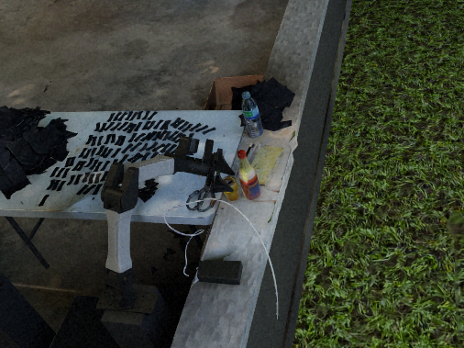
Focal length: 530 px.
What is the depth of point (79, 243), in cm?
273.4
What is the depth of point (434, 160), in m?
2.934
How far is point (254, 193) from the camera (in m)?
1.898
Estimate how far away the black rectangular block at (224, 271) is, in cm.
173.8
